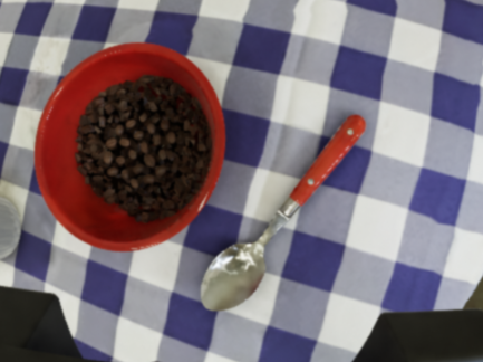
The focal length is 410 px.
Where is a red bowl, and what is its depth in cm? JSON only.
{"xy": [54, 132], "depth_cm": 33.1}
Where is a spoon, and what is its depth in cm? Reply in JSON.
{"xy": [225, 272], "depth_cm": 32.8}
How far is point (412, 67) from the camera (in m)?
0.309
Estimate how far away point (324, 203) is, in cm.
32.2
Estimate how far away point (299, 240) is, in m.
0.325
